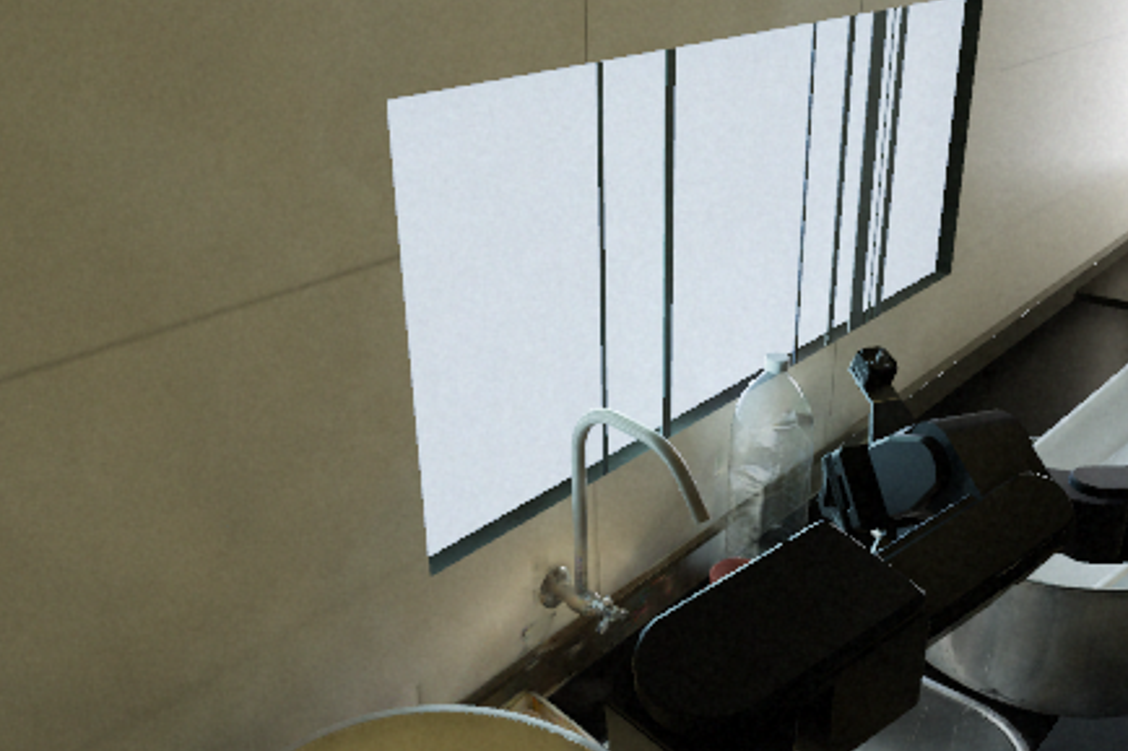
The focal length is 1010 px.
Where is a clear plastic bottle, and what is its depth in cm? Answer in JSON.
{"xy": [765, 450], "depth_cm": 129.2}
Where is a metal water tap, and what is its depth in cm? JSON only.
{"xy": [560, 588], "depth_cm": 118.4}
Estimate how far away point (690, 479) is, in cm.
96.3
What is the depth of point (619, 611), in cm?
113.6
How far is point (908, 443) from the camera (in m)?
0.712
